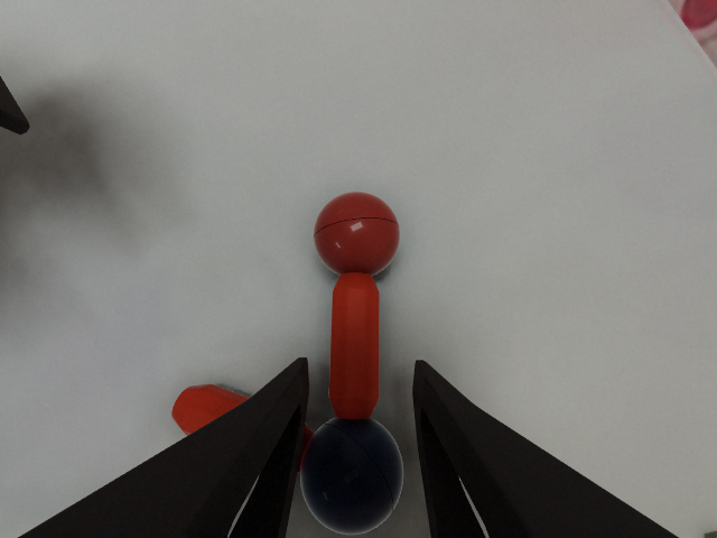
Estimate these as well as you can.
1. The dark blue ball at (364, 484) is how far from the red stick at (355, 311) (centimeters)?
5.3 cm.
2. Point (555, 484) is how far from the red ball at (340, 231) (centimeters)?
9.0 cm.
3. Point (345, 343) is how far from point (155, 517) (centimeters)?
7.8 cm.
